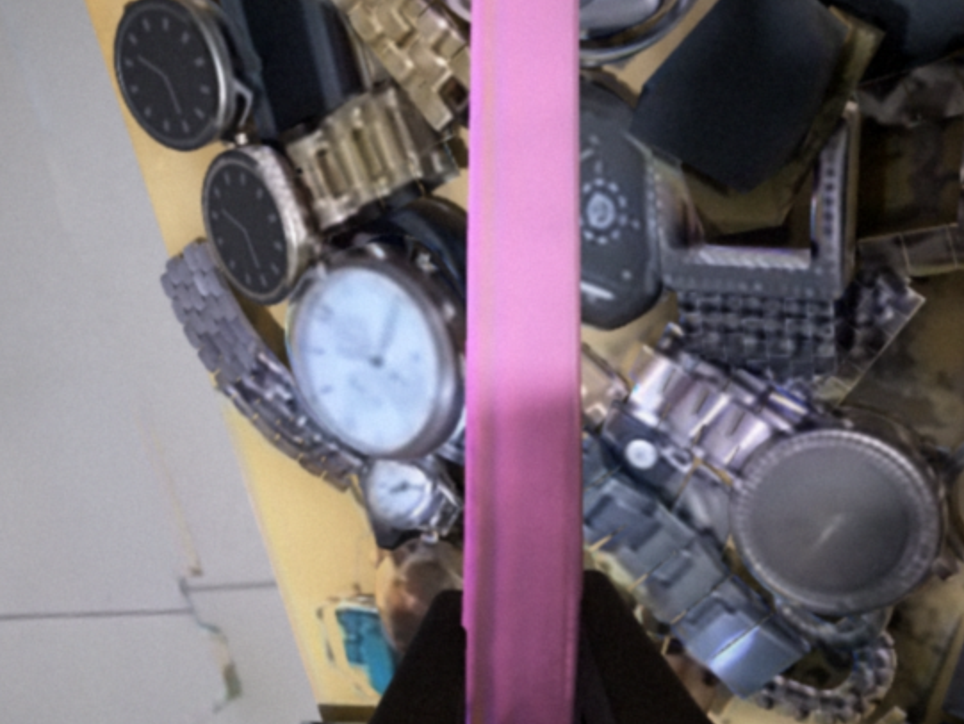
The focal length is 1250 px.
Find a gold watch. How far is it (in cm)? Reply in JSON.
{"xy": [248, 191], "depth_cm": 27.3}
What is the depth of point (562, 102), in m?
0.118
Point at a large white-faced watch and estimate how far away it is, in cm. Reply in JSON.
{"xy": [350, 346], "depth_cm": 27.2}
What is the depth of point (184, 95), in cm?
27.3
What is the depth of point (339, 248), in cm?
27.8
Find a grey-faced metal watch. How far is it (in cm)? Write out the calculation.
Location: (827, 519)
Opposite edges: (657, 431), (958, 563)
Span in the image = sqrt((958 - 657)^2 + (563 - 431)^2) = 329 px
Real span ≈ 6.5 cm
Distance = focal length * real span / span in the image = 1250 * 6.5 / 329 = 24.7 cm
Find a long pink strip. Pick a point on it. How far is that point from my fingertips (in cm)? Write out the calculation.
Where the fingertips would meet: at (519, 622), depth ≈ 13.7 cm
Long pink strip: at (531, 441), depth ≈ 12.1 cm
Forward = object depth - fingertip depth = 12.1 - 13.7 = -1.6 cm
Right of the fingertips ≈ 0.1 cm
Down from the fingertips ≈ -2.1 cm
Straight-line distance = sqrt(forward^2 + right^2 + down^2) = sqrt((-1.6)^2 + 0.1^2 + (-2.1)^2) = 2.6 cm
